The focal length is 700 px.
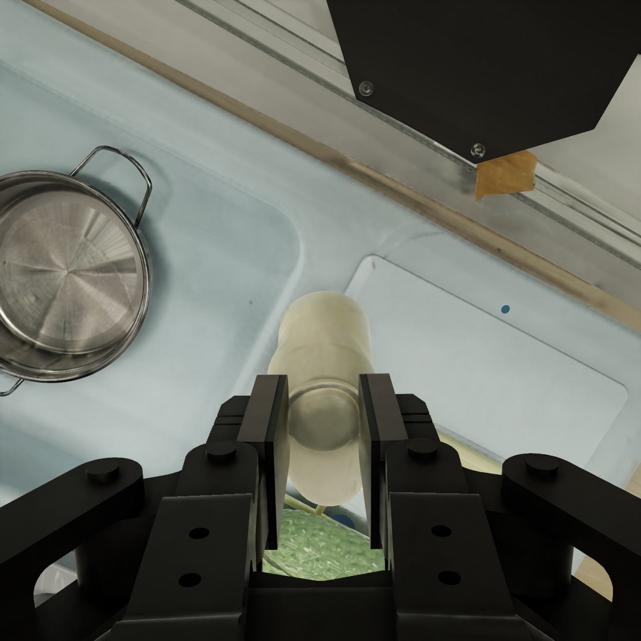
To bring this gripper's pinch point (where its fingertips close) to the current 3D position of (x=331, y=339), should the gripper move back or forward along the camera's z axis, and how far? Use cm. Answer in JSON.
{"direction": "forward", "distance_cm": 2.8}

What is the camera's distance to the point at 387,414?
133 mm

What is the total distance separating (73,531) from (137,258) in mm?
262

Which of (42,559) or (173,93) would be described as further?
(173,93)

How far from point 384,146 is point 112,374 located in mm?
187

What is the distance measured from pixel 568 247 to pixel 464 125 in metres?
0.092

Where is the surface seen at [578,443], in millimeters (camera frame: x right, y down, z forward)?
(110, 53, 298)

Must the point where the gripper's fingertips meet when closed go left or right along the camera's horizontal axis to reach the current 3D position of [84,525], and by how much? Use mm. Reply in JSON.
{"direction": "left", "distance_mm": 35}

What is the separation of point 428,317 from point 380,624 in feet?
0.711

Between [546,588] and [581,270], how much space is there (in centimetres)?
30.6

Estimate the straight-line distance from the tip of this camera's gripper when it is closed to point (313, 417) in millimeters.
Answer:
7

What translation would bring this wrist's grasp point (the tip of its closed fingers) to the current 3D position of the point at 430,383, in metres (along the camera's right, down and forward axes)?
(0.046, 0.003, 0.139)

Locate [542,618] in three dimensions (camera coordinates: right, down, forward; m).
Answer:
(0.034, 0.045, 0.105)

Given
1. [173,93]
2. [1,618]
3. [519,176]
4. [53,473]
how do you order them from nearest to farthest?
[1,618]
[173,93]
[53,473]
[519,176]

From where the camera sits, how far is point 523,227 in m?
0.381

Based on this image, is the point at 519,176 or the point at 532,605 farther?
the point at 519,176

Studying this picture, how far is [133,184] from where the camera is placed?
0.341 meters

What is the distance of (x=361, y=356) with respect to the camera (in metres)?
0.181

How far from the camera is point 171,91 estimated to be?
0.278 metres

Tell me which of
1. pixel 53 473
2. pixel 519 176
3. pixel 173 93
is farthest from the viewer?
pixel 519 176

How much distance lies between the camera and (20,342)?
352 mm

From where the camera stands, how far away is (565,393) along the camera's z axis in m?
0.294

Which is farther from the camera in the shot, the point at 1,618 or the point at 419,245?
the point at 419,245

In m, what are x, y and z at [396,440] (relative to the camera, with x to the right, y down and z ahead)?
(0.013, 0.021, 0.122)

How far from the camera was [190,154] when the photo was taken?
0.281 m

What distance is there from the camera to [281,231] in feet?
1.127

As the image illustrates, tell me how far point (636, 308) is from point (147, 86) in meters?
0.283
